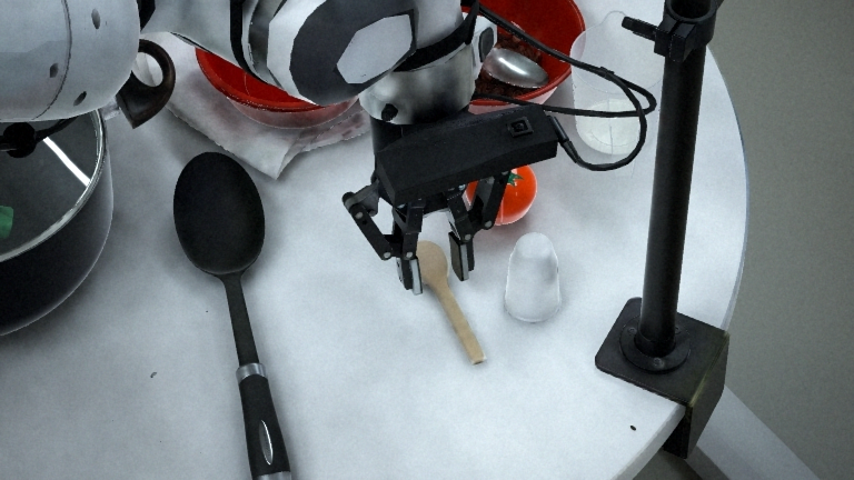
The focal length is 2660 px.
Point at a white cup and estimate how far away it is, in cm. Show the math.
Pixel: (525, 297)
Edges: (507, 278), (557, 278)
Size in the image = 557 - 507 = 50 px
Actual size ≈ 4.0 cm
Depth = focal length × actual size / size in the image = 2660 × 4.0 / 50 = 212.8 cm
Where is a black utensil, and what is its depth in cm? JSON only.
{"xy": [206, 206], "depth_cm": 216.3}
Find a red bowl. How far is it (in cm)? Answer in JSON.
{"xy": [265, 118], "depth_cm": 220.1}
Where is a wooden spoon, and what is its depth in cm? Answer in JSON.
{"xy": [430, 269], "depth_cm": 213.7}
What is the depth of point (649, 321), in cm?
203.8
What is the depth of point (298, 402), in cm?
205.7
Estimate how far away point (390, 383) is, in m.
2.068
